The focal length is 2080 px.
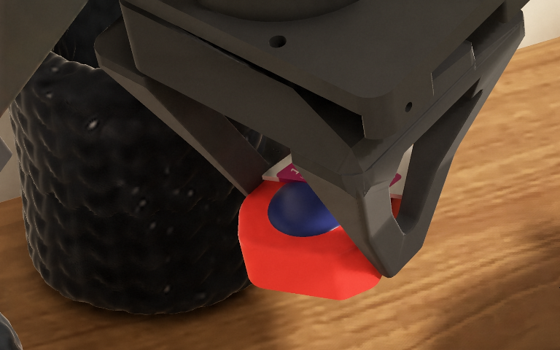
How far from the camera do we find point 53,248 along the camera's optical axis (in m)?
0.627

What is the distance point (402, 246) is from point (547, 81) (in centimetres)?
18.6

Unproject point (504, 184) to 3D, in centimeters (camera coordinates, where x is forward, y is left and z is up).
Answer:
(66.5, -7.2, -0.3)

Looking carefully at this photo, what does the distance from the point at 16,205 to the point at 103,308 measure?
0.063 m

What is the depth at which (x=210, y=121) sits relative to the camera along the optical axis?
52.7cm

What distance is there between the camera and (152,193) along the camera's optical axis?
60.0 centimetres

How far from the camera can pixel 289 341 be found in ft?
2.038

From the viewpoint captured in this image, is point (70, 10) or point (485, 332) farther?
point (485, 332)

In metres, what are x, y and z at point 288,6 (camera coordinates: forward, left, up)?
(0.461, -0.002, 0.037)

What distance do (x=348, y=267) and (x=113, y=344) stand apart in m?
0.119

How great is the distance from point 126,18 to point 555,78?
0.252m

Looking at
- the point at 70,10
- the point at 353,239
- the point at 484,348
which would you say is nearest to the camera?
the point at 70,10

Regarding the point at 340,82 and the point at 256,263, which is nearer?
the point at 340,82

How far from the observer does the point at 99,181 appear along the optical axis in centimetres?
59.8

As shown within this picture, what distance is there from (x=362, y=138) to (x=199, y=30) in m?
0.045

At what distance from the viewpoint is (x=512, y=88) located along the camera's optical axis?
0.702 m

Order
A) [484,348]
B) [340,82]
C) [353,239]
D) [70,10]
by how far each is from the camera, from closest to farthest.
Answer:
[70,10]
[340,82]
[353,239]
[484,348]

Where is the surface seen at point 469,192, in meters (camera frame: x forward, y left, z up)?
(0.664, -0.061, -0.005)

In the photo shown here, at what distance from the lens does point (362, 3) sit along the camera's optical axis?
46.5 cm

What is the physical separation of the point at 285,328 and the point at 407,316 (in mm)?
37

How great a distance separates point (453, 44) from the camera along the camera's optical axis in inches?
18.02

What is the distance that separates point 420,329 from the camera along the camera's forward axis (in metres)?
0.620
